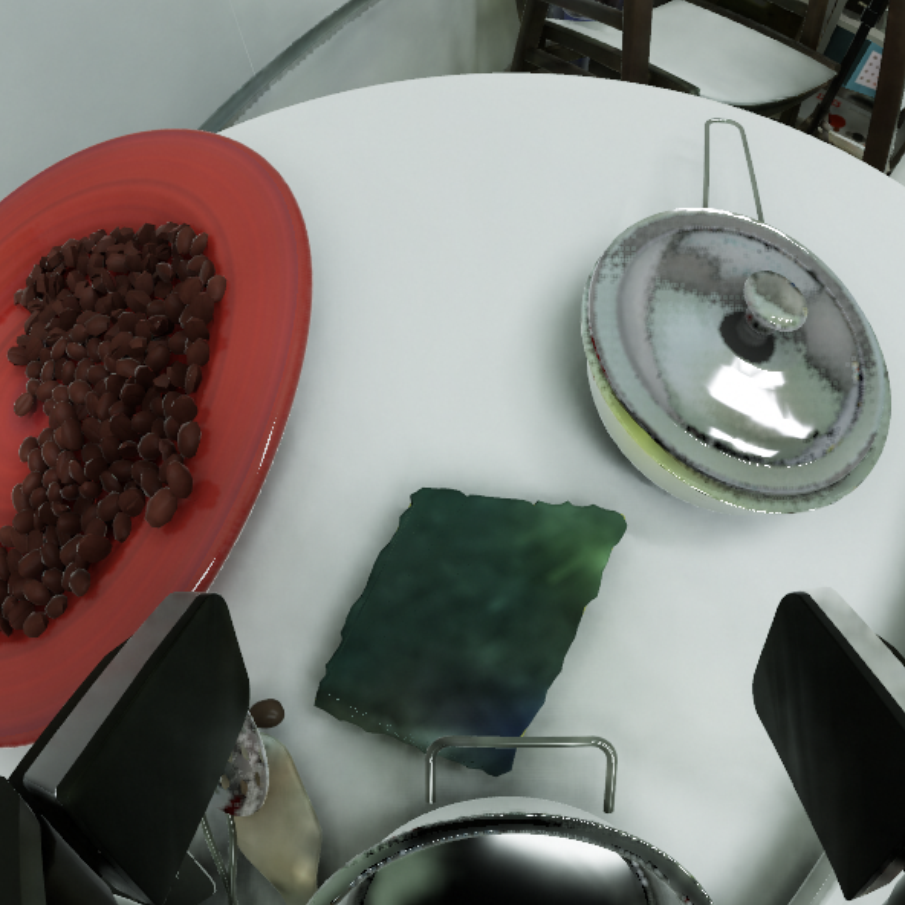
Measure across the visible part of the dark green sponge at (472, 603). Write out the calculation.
True span ~ 6.7 cm
Edges: (411, 745), (518, 500)
Span in the image = sqrt((518 - 411)**2 + (745 - 500)**2) = 267 px
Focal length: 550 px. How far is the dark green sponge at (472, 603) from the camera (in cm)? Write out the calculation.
Depth = focal length * true span / span in the image = 550 * 6.7 / 267 = 13.8 cm
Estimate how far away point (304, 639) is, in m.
0.145
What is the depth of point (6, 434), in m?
0.158
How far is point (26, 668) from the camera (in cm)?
12.0
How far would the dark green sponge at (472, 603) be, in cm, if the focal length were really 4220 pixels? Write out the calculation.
Depth = focal length * true span / span in the image = 4220 * 6.7 / 267 = 105.9 cm
